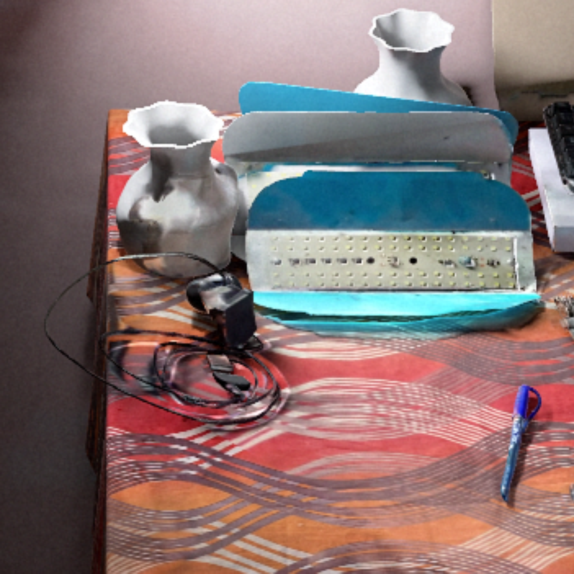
the white vase at (164,216) depth value (metres): 3.1
